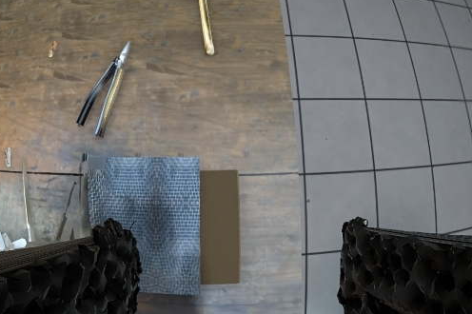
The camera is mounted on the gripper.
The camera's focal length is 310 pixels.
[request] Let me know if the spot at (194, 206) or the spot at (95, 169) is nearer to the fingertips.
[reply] the spot at (194, 206)
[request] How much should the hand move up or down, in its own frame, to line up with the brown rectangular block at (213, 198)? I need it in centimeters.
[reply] 8.5 cm down
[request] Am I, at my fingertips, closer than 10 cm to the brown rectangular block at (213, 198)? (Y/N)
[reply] N
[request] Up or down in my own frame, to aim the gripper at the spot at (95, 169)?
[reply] down
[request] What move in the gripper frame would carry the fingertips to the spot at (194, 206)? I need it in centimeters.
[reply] 2.6 cm left / 9.1 cm down / 22.9 cm forward
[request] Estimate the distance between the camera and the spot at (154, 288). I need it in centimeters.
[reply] around 28.4 cm
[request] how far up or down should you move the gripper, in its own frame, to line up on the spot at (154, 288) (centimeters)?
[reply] 17.1 cm down
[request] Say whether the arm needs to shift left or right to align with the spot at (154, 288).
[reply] left
